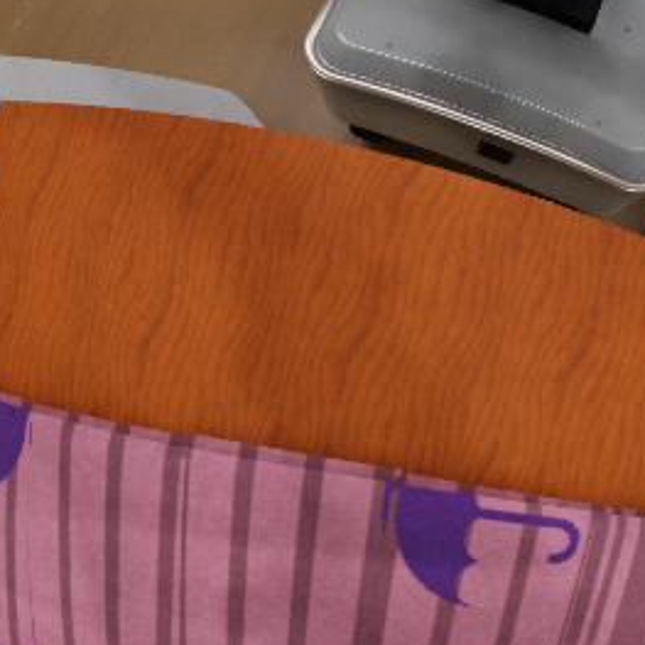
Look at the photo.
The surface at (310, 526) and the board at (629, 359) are 14 cm apart.
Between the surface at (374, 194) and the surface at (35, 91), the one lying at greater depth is the surface at (35, 91).
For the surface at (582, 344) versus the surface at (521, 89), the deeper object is the surface at (521, 89).
